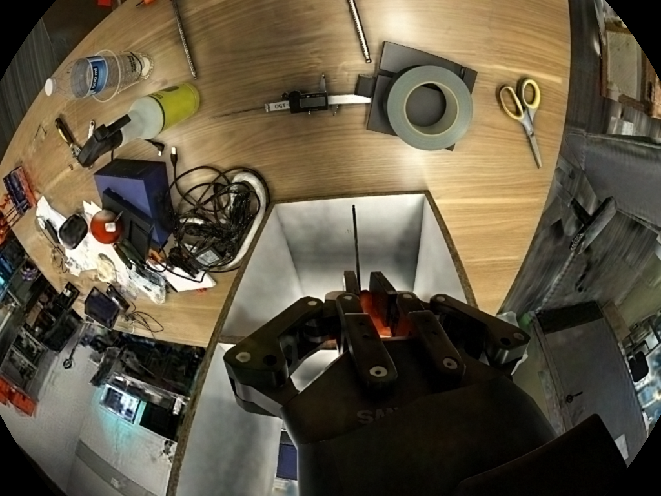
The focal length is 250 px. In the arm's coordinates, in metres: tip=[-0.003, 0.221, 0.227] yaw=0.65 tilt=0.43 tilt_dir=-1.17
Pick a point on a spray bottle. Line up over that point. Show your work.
Spray bottle: at (151, 110)
Going straight down, the gripper lands at: (357, 142)
Offset right in the image ~ -0.290 m
Offset up in the image ~ 0.095 m
Image right, in the arm's axes = (cos(yaw), sin(yaw)) = (cos(0.65), sin(0.65)) = (0.796, 0.605)
Image up, in the arm's axes = (-sin(yaw), cos(yaw)) = (-0.605, 0.796)
Move = offset right * image right + offset up * image up = -0.290 * (0.796, 0.605) + 0.095 * (-0.605, 0.796) = (-0.288, -0.100) m
Goal = tip + move = (-0.003, 0.221) + (-0.288, -0.100) = (-0.291, 0.121) m
Length of the move = sqrt((-0.288)**2 + (-0.100)**2) = 0.305 m
Lined up already (within 0.02 m)? 0.305 >= 0.02, so no
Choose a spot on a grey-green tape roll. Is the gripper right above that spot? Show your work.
Grey-green tape roll: at (460, 116)
Going straight down, the gripper lands at: (357, 142)
Offset right in the image ~ 0.141 m
Offset up in the image ~ 0.086 m
Image right, in the arm's axes = (cos(yaw), sin(yaw)) = (cos(0.65), sin(0.65)) = (0.796, 0.605)
Image up, in the arm's axes = (-sin(yaw), cos(yaw)) = (-0.605, 0.796)
Move = offset right * image right + offset up * image up = 0.141 * (0.796, 0.605) + 0.086 * (-0.605, 0.796) = (0.060, 0.154) m
Goal = tip + move = (-0.003, 0.221) + (0.060, 0.154) = (0.057, 0.375) m
Length of the move = sqrt(0.060**2 + 0.154**2) = 0.165 m
Lined up (within 0.02 m)? 0.165 >= 0.02, so no
